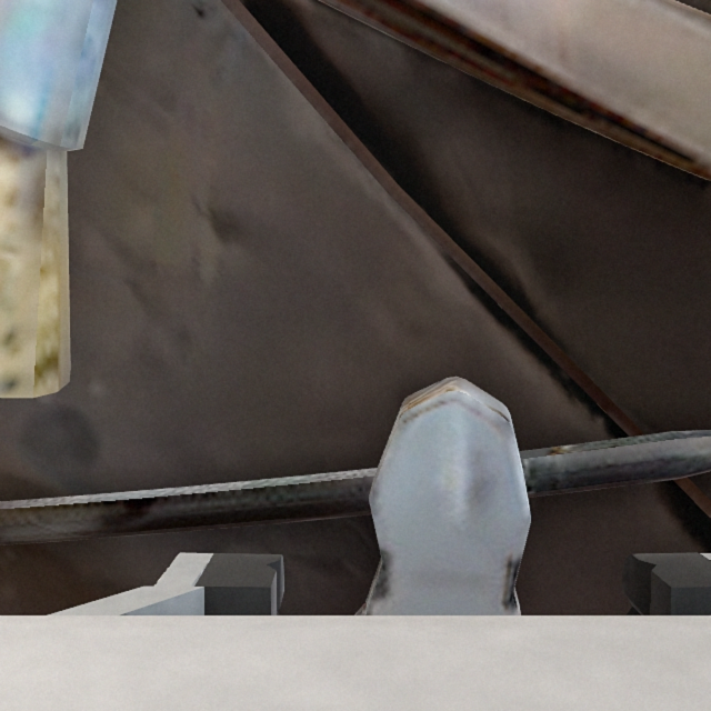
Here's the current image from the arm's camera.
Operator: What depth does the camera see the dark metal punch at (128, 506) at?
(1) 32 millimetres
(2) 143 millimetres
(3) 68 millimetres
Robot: 2
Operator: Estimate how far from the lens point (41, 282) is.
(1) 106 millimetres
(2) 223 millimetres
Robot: 1
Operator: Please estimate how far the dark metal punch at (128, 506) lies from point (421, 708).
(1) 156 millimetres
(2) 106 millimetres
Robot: 2
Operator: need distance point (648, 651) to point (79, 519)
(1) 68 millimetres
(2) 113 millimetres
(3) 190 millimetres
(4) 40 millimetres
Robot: 2
